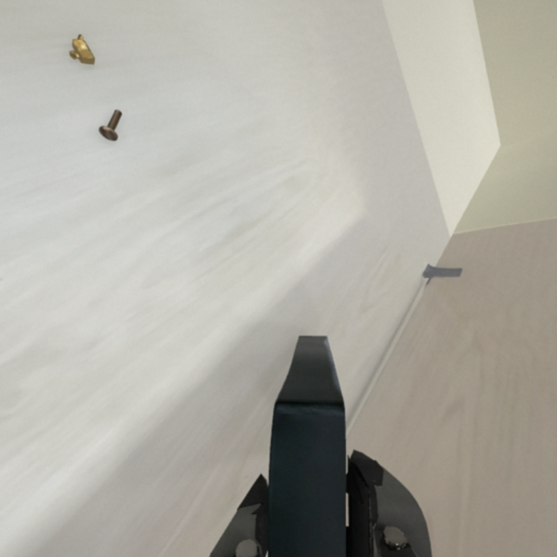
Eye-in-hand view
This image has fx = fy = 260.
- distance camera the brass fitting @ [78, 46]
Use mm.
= 178
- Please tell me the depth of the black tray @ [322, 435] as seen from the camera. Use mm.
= 118
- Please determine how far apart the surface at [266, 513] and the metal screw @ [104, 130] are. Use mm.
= 246
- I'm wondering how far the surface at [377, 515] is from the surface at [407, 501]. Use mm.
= 13
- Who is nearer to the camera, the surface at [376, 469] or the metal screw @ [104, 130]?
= surface at [376, 469]
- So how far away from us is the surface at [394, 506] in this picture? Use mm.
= 103
